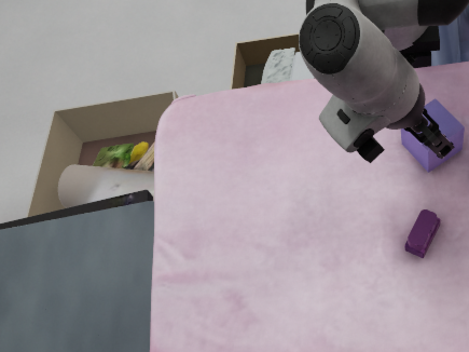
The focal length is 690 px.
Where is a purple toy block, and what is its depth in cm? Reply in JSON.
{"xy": [425, 229], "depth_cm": 100.1}
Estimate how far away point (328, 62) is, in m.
0.71
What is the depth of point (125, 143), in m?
1.87
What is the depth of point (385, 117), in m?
0.81
